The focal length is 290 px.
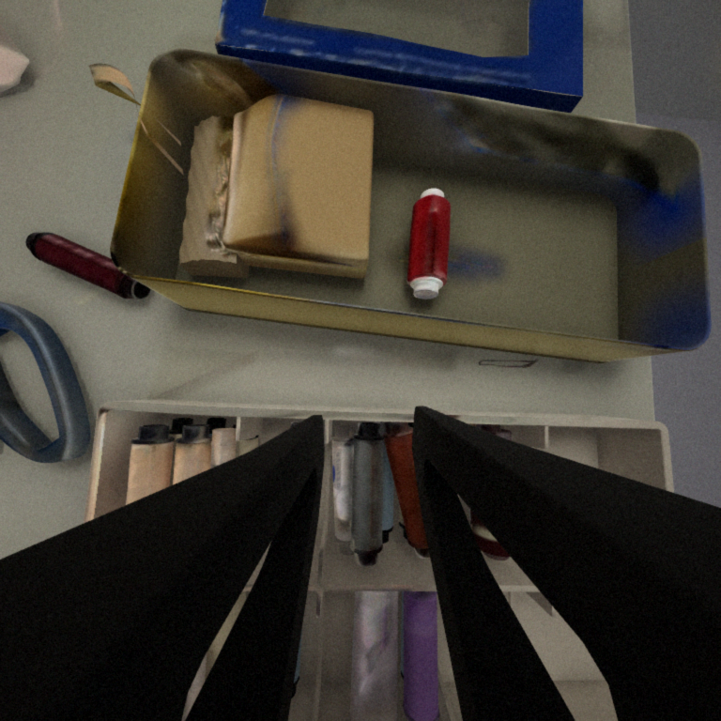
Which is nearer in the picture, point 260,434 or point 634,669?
point 634,669

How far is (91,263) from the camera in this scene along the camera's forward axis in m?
0.144

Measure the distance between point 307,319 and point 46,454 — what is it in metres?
0.137

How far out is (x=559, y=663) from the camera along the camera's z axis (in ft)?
0.477

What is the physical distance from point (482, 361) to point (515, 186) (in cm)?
11.3

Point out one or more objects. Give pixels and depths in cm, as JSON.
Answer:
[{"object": "grey thread spool", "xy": [372, 515], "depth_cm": 12.4}, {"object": "maroon thread spool", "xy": [73, 253], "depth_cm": 14.5}, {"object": "purple thread spool", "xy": [415, 679], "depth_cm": 11.8}, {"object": "large red thread spool", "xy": [436, 209], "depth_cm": 15.0}]

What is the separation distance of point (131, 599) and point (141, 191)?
167 millimetres

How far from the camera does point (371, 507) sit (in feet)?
0.407

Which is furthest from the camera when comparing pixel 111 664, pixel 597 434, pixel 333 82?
pixel 597 434

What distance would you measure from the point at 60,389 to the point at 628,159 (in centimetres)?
31.5

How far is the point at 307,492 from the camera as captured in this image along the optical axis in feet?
0.218

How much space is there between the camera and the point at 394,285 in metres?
0.165

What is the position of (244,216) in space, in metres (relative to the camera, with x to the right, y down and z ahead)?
(-0.056, -0.070, 0.138)

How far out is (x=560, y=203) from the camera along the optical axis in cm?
17.7

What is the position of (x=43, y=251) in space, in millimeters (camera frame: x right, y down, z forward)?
(-160, -55, 144)

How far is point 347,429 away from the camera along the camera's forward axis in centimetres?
14.1

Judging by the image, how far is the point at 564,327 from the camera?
6.60 inches
